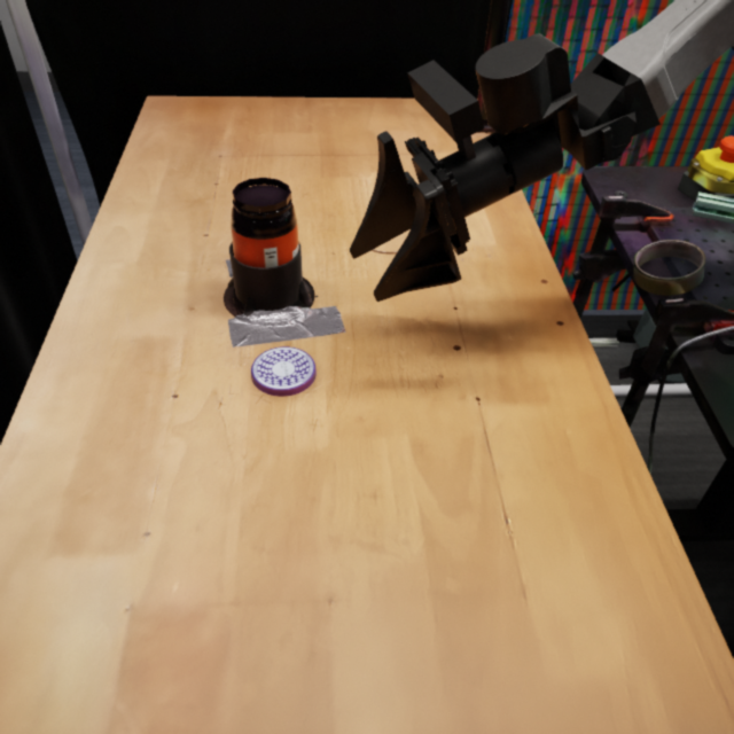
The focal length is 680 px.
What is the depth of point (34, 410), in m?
0.659
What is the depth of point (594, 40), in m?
1.434
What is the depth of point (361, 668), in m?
0.490
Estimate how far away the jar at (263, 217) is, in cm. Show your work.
Real size ≈ 9.6 cm
Edges: (259, 177), (268, 267)
Apparent size = sqrt((268 - 259)^2 + (267 - 177)^2) = 90 px
Distance from the camera = focal length * real size / apparent size = 680 * 9.6 / 90 = 72.5 cm
